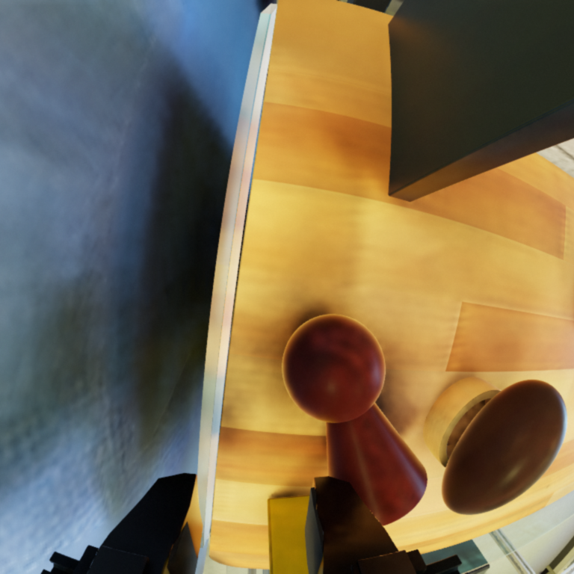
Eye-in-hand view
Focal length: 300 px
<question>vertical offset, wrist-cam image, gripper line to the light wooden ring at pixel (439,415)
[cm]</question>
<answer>up 1.2 centimetres</answer>
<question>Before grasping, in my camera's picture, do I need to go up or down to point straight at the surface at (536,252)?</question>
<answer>up</answer>
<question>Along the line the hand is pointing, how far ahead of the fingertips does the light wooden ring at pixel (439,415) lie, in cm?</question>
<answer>approx. 1.9 centimetres</answer>
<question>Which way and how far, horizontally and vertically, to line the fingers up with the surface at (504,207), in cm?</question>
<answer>right 10.7 centimetres and up 9.7 centimetres</answer>
